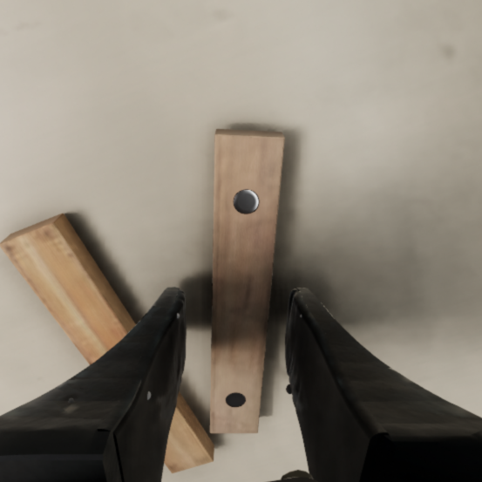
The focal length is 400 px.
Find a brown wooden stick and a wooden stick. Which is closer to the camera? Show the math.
Brown wooden stick: at (48, 263), depth ≈ 11.6 cm
Wooden stick: at (230, 401), depth ≈ 14.3 cm
Compare the depths: 11.6 < 14.3
Closer: brown wooden stick
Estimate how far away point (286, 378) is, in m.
0.15
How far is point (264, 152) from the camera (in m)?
0.10
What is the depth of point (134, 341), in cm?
9.2
